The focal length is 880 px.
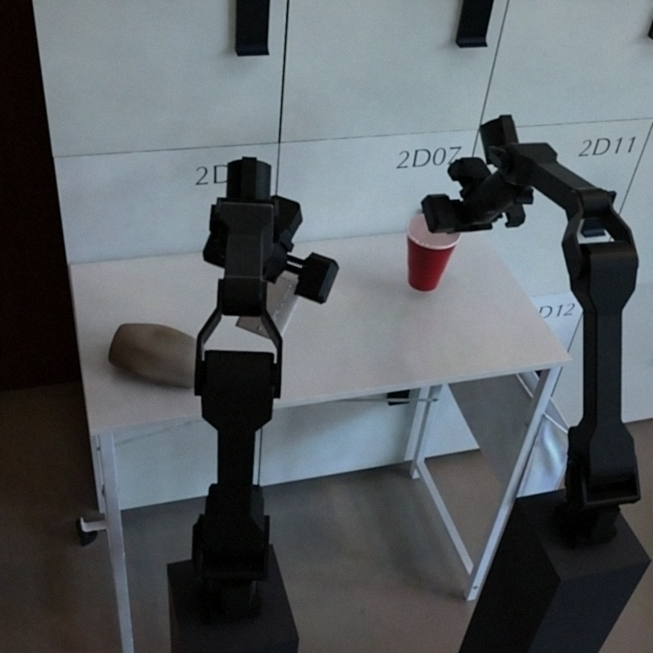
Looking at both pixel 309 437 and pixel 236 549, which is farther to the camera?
pixel 309 437

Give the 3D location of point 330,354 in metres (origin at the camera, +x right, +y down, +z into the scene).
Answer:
(0.007, 0.047, 1.454)

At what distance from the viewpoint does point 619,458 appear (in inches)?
45.04

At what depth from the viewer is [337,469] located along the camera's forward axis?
2.199 m

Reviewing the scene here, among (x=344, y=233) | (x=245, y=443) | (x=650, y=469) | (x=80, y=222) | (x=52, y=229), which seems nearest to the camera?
(x=245, y=443)

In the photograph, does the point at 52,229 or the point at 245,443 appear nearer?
the point at 245,443

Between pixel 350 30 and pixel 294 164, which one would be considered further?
pixel 294 164

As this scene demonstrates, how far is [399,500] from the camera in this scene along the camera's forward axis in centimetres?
219.1

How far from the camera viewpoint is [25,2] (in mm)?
1707

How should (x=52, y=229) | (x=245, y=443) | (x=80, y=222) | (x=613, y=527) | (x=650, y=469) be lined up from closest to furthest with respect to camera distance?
(x=245, y=443), (x=613, y=527), (x=80, y=222), (x=52, y=229), (x=650, y=469)

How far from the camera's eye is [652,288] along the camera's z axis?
2083 millimetres

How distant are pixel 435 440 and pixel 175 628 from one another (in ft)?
3.980

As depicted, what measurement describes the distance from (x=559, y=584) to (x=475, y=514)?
1016mm

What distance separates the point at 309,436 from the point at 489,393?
48.1 centimetres

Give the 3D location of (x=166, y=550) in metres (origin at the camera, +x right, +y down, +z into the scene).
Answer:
(-0.368, 0.514, 2.025)

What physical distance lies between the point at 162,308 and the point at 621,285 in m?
0.761

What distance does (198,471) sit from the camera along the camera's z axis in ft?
6.744

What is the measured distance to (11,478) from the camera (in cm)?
213.6

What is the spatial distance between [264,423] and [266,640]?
1.143 ft

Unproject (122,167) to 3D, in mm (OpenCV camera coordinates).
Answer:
(-342, -267, 1478)

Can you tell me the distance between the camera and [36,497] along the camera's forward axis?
210.2cm

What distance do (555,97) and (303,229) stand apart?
1.727 feet

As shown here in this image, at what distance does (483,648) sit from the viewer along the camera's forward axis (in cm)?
144.7
